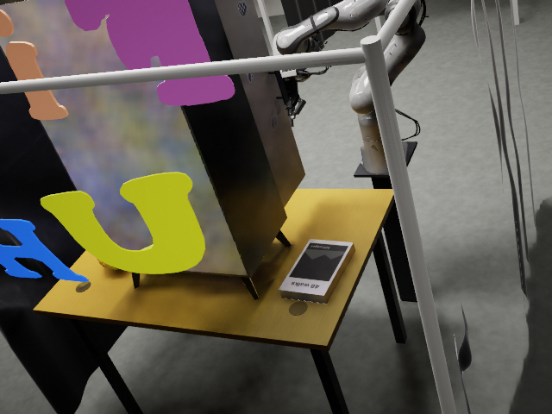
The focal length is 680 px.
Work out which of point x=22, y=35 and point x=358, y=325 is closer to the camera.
Point x=22, y=35.
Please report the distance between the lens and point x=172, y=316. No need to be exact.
Around 2.3 m.
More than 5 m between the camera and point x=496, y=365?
No.
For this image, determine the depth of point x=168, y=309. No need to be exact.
Around 2.3 m.
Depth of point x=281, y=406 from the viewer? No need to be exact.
Around 2.8 m.
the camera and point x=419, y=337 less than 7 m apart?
Yes.
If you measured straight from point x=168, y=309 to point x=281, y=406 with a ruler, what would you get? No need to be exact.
Around 0.8 m.
